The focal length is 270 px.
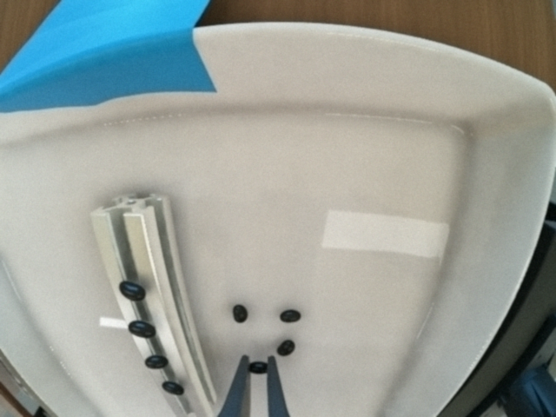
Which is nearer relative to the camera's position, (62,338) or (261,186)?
(261,186)

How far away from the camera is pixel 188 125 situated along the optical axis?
7.6cm

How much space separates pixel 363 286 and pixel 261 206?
5.1cm

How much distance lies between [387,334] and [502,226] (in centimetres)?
7.0

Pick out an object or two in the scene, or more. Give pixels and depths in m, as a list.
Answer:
- black bean (144, 329): 0.074 m

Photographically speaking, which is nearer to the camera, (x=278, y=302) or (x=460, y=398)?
(x=278, y=302)

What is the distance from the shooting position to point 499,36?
6.4 cm

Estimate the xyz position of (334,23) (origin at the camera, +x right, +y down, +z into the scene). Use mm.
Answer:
(18, -57, 68)

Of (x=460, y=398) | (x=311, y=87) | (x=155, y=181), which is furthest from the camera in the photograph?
(x=460, y=398)

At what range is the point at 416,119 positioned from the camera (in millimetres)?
74

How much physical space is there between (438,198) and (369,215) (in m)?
0.03

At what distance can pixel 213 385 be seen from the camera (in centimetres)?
12.2

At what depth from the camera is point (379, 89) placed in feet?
0.20

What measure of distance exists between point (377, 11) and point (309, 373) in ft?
0.52

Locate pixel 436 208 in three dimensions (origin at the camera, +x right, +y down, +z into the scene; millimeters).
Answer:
(58, 0, 86)

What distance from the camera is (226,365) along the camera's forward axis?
11.4cm

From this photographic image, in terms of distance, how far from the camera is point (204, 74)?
5.4 cm

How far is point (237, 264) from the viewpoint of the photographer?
93 millimetres
